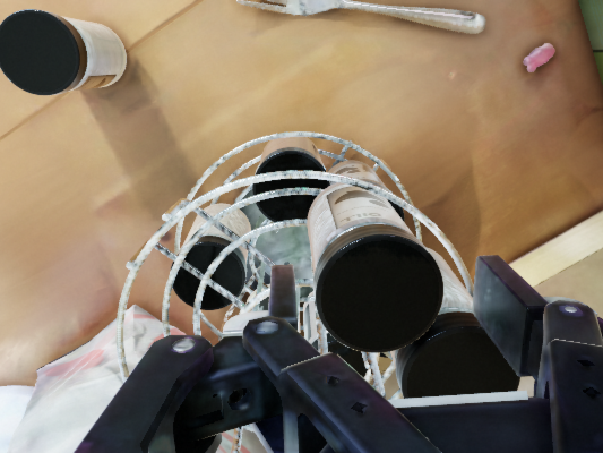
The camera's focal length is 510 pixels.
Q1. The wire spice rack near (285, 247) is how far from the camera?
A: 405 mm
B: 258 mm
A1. A

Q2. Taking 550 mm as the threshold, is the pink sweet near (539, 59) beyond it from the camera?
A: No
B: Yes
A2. A

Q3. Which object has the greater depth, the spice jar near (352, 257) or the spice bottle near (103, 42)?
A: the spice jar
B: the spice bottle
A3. B

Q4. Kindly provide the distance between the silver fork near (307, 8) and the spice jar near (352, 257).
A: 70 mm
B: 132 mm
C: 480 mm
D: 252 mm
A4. D

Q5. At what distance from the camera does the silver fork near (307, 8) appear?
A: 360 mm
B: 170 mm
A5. A

